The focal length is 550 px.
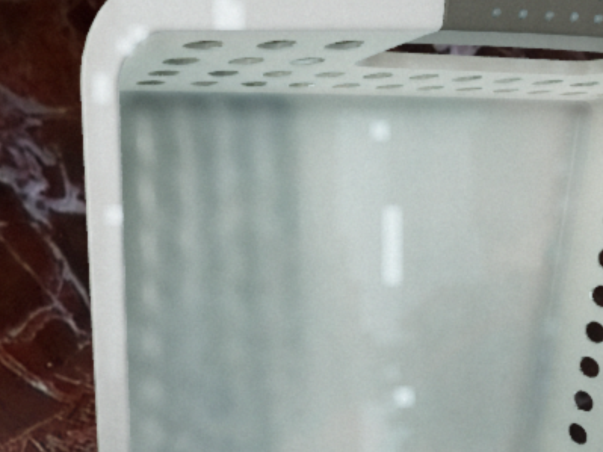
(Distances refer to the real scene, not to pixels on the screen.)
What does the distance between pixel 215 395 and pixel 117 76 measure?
136 mm

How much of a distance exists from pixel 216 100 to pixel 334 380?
11.3 centimetres

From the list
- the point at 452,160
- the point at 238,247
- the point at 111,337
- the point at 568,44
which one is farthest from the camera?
the point at 452,160

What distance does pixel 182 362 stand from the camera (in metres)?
0.183

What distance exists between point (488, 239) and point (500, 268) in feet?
0.048

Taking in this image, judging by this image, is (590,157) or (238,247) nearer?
(238,247)

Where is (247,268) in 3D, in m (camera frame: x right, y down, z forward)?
(-0.019, 0.015, 0.188)

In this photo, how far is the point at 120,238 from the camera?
0.286ft

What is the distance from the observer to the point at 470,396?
245 millimetres

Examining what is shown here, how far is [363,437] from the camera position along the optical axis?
0.734 feet

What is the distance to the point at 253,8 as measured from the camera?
0.092 metres

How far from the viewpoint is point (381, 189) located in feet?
0.679

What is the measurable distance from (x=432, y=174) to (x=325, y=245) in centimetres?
4.9

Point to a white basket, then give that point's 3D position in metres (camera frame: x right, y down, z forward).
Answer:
(245, 297), at (-0.020, 0.025, 0.189)

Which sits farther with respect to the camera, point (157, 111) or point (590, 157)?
point (590, 157)

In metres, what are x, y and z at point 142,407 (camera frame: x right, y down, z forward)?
(-0.054, 0.062, 0.179)

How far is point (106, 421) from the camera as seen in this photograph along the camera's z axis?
0.297ft

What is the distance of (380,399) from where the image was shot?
0.735 ft
